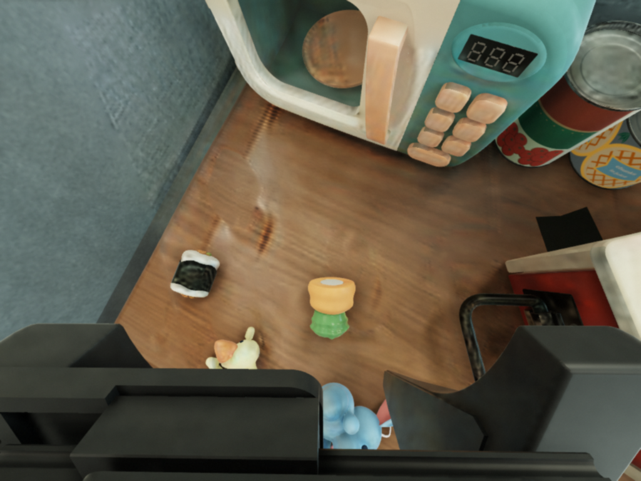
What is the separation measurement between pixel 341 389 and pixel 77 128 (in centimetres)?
28.5

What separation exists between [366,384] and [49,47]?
1.125ft

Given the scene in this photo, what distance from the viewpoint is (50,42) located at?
0.18 metres

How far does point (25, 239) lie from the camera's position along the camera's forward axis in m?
0.20

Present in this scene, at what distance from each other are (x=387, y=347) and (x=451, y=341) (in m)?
0.05

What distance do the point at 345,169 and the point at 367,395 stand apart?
203 mm

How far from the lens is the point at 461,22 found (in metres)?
0.12

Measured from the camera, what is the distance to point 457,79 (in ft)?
0.49

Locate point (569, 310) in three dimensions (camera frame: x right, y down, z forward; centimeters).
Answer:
(15.8, 4.4, 16.7)

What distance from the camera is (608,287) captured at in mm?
132

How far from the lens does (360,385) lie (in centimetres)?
22.4

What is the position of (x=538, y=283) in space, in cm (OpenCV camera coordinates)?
(15.8, 3.1, 19.1)

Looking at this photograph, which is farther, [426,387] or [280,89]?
[280,89]

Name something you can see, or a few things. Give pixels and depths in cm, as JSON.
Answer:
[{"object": "yellow plush duck toy", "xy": [236, 357], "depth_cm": 21.3}]

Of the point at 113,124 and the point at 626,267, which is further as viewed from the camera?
the point at 113,124

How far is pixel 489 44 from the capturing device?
0.12 meters

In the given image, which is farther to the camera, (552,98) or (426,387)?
(552,98)

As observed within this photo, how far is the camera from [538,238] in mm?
228
